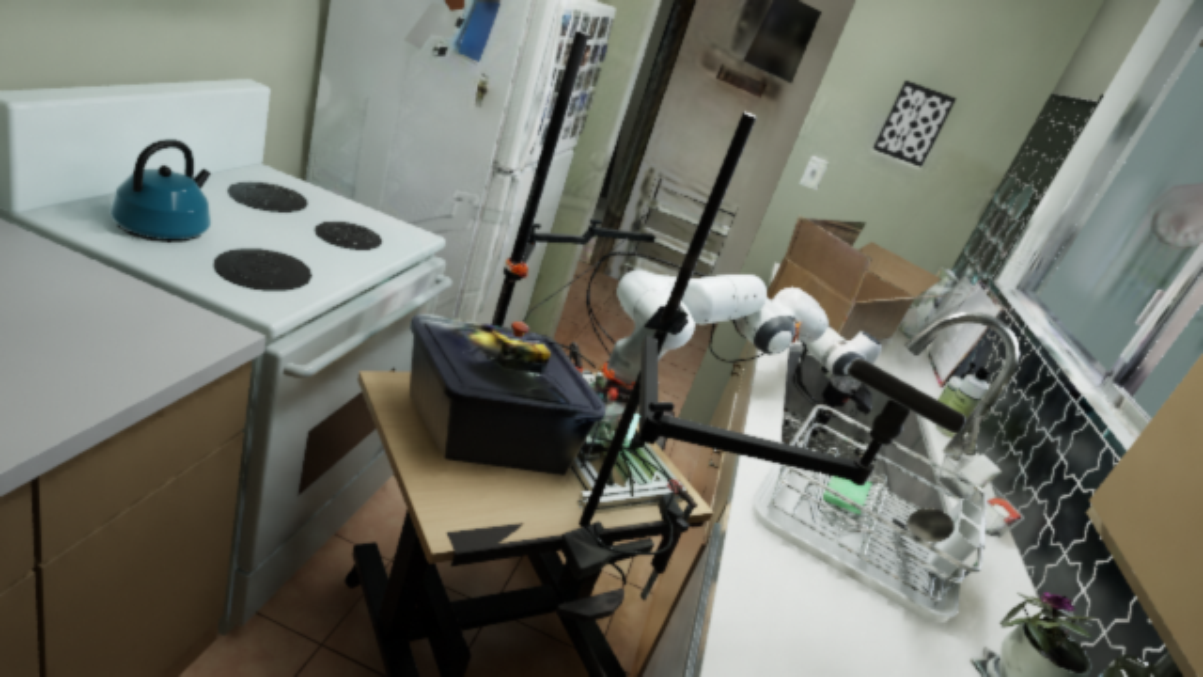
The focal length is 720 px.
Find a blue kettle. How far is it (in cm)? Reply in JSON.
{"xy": [155, 202], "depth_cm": 154.7}
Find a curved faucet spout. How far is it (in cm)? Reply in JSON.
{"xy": [929, 333], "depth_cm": 179.6}
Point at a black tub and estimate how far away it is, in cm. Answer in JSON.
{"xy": [461, 362], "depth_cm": 156.5}
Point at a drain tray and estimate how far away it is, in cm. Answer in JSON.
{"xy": [805, 542], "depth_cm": 133.8}
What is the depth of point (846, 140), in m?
2.80
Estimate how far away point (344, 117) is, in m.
2.41
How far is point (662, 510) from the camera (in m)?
1.63
